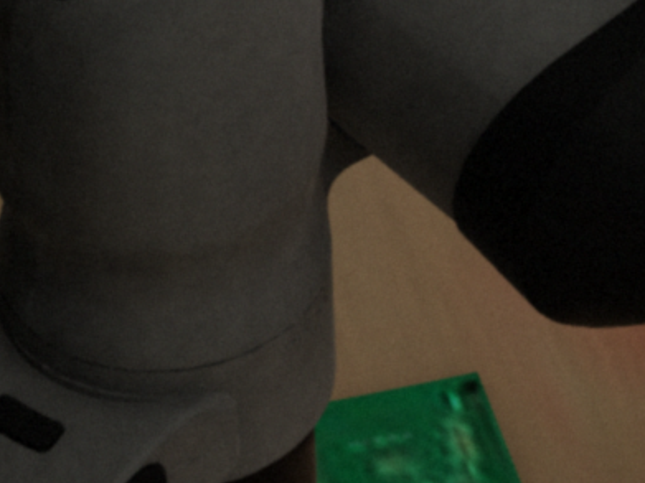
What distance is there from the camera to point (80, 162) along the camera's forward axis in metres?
1.131

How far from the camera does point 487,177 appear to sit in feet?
3.721

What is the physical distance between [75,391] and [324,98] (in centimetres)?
10.1

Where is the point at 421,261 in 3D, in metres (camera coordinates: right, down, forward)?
(0.035, 0.007, 1.629)

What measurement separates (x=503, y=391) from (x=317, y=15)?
0.458 metres

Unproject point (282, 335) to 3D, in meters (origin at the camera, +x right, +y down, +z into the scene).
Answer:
(-0.010, 0.024, 1.187)

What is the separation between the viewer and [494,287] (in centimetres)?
162.0

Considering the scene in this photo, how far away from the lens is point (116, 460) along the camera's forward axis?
1.177m

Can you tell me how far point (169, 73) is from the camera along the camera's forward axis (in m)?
1.111

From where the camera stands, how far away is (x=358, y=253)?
1632 mm

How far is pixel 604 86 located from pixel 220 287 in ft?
0.392

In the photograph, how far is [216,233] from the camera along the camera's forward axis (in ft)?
3.766

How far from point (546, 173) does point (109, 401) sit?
14.1cm

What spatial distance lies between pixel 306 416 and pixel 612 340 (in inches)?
15.77

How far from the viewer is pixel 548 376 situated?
1592 mm

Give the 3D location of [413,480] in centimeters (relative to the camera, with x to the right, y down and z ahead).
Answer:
(3.1, 8.0, 155.4)

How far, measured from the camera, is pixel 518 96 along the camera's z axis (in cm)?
112.5

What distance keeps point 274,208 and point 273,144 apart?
0.069ft
